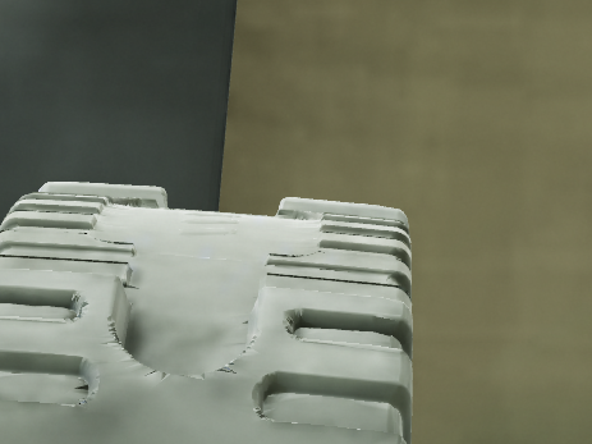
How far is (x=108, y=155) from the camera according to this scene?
0.967m

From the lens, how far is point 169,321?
0.423 metres

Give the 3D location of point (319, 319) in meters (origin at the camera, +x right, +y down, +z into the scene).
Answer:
(0.003, 0.011, 0.417)

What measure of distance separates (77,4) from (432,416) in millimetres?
215

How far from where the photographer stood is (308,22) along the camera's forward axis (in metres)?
1.054

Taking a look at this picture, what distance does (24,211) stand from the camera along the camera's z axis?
17.89 inches

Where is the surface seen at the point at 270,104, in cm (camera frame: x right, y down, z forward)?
(-0.8, -3.5, 106.1)

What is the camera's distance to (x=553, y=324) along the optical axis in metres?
1.096

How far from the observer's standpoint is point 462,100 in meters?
1.068

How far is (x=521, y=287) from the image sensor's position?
1090mm

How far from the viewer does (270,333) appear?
1.355 feet

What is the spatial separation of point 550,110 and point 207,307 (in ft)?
2.144

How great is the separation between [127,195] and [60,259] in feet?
0.225

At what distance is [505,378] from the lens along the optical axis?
1100 mm

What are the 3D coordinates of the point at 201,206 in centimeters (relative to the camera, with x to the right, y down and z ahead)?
(-2.6, -0.4, 97.5)
